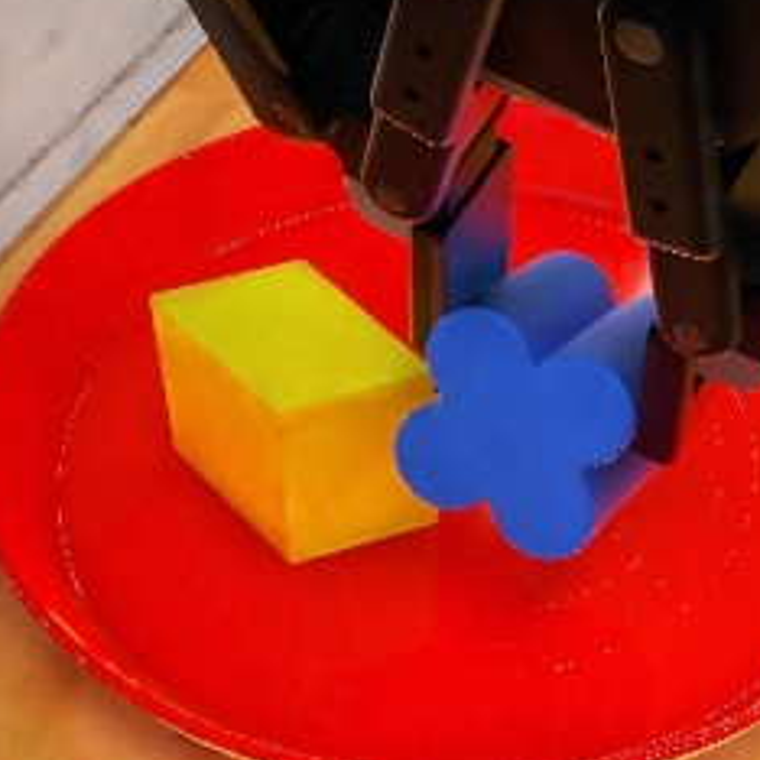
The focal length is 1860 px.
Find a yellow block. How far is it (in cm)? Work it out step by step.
Position in the image: (280, 349)
Endpoints: (269, 266), (336, 551)
Apparent span = √((336 − 269)² + (551 − 266)²) = 293 px
Physical span ≈ 5.3 cm
Depth = focal length × physical span ÷ apparent span = 1860 × 5.3 ÷ 293 = 33.6 cm
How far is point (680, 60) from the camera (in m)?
0.210
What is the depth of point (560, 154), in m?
0.417
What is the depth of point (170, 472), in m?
0.352
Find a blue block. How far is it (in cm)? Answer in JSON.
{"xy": [550, 404], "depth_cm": 28.7}
